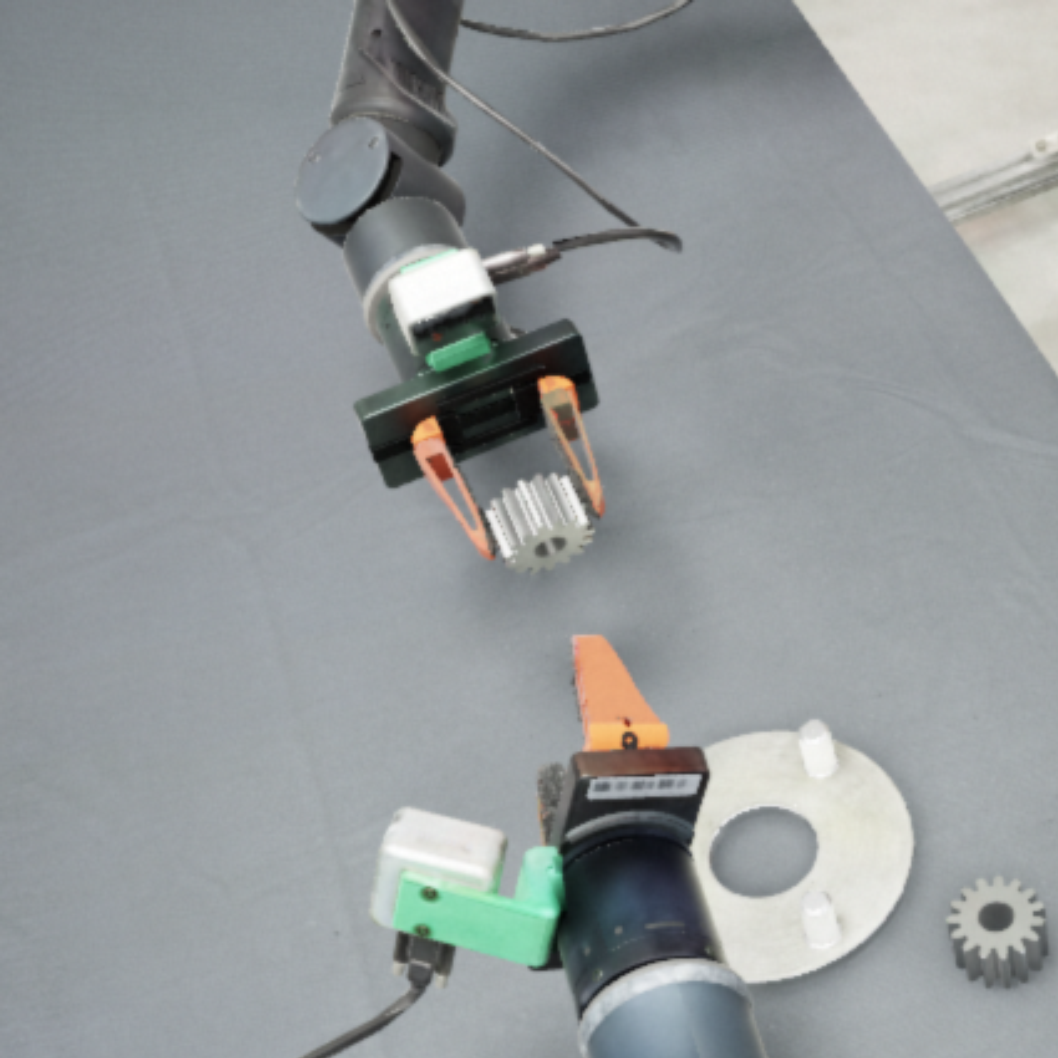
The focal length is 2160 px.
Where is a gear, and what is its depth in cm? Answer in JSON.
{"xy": [1001, 949], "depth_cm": 91.1}
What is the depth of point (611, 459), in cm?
118.0
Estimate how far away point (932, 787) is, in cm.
100.3
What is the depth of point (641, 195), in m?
1.33
